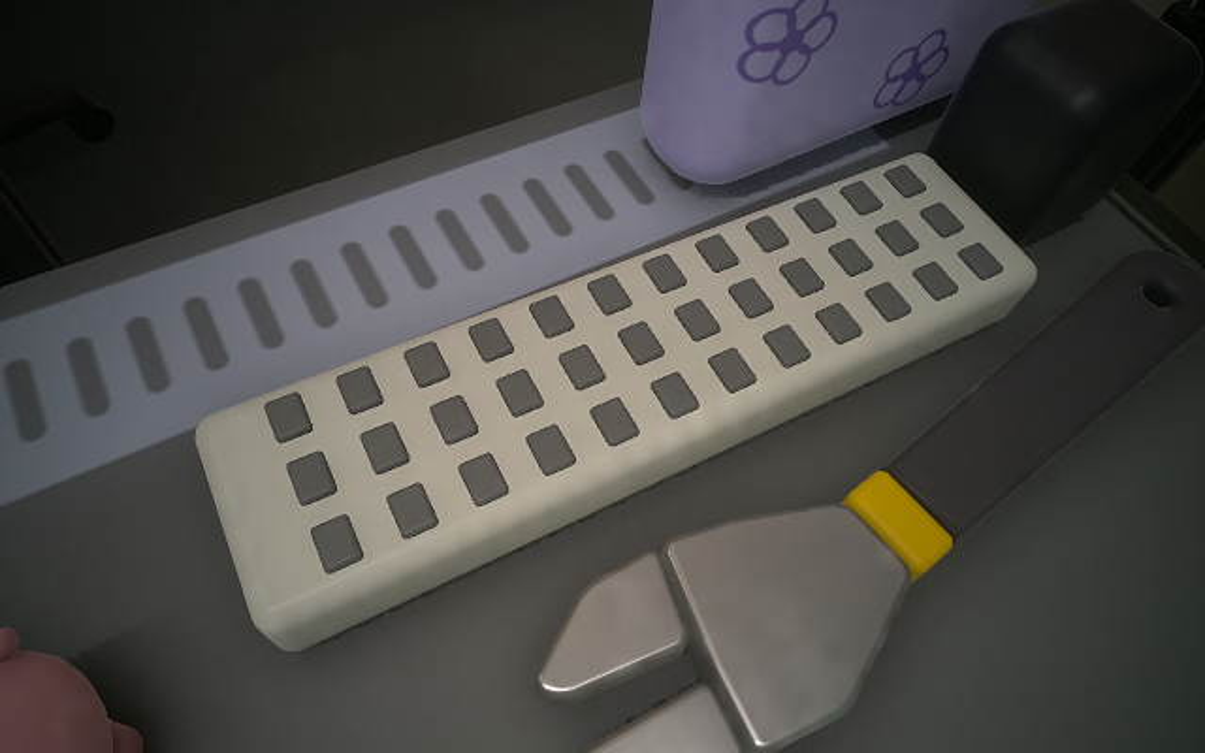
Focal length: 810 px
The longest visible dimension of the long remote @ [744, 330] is 0.156 meters.
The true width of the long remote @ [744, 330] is 0.041 meters.
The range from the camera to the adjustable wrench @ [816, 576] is 0.132 meters.
